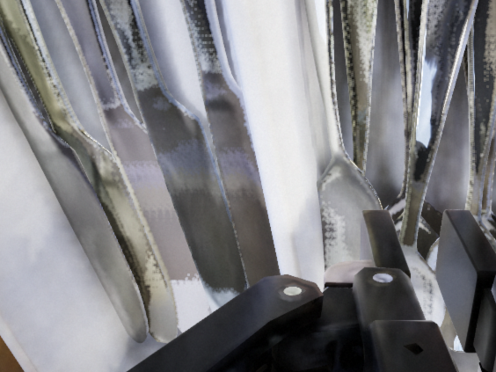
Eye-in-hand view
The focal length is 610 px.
**Using the camera on the wrist, should the hand be nudged up or down to point right at the knife at pixel 181,127? Answer in a sentence.**
Nudge it up.

**The knife at pixel 181,127 - right of the hand or not? Yes or no?**
No.

**Side offset from my fingertips to the point at 417,156? Tell me briefly.**
0.2 centimeters right, roughly.

**Up or down in my own frame, to aim at the spoon at pixel 487,62? Answer in a sentence.**
It has to go up to point at the spoon at pixel 487,62.

**Estimate the sideways and vertical offset of the point at 495,102 from the gripper's line of sight. Answer in a sentence.**
I'd say 2.3 centimeters right and 3.4 centimeters up.

**From the tips of the fingers, how far forward along the approach axis is the silverware at pixel 155,209? Answer in a sentence.**
The silverware at pixel 155,209 is 5.0 centimeters ahead.

**You're trying to reach the silverware at pixel 155,209. Move left or right? Answer in a sentence.**
The answer is left.

**What's the fingertip-to-target distance if the target is the point at 375,186? Answer in a sentence.**
That's about 5.0 centimeters.

